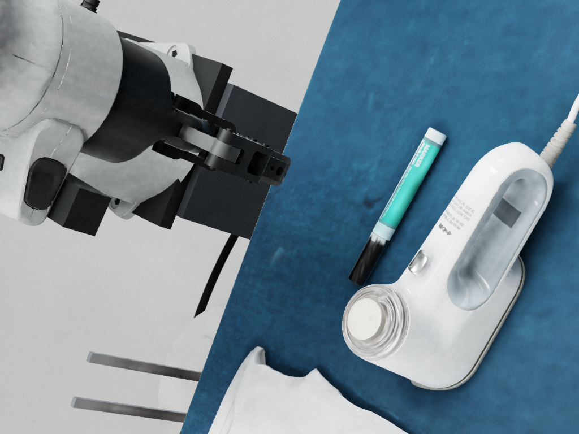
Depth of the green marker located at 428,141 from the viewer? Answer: approx. 94.4 cm
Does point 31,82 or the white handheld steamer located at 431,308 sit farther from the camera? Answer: the white handheld steamer located at 431,308
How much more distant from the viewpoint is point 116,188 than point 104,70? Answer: approx. 47.2 cm
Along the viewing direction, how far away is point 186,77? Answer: approx. 114.2 cm
